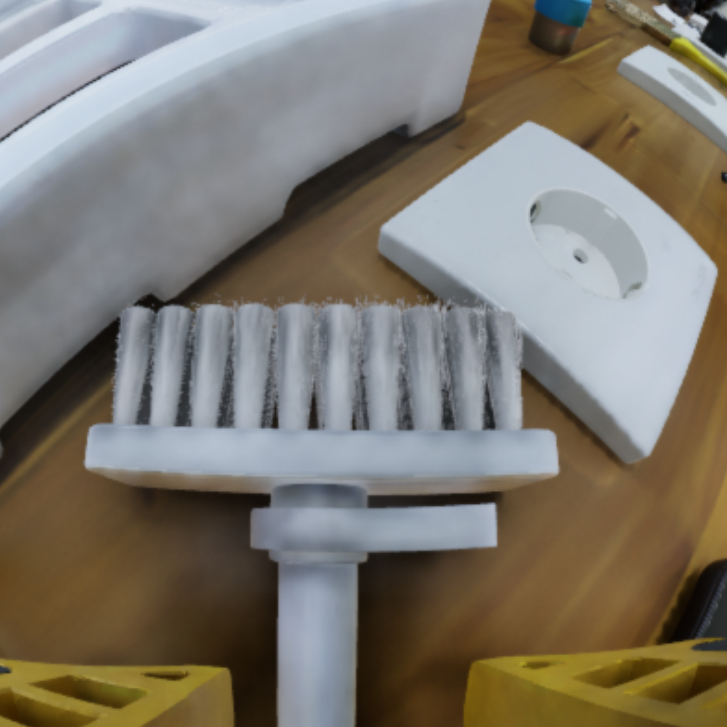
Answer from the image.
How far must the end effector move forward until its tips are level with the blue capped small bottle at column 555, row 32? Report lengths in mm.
88 mm

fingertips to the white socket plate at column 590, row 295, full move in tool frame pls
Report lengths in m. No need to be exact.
Right 0.06 m / up 0.07 m / forward 0.03 m

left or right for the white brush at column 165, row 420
Left

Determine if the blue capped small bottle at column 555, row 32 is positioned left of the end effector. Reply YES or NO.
NO

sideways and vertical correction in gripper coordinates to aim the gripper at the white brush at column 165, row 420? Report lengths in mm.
Left 29 mm / up 45 mm

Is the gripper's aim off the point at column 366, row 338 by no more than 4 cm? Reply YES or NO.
NO

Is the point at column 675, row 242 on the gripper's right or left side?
Right

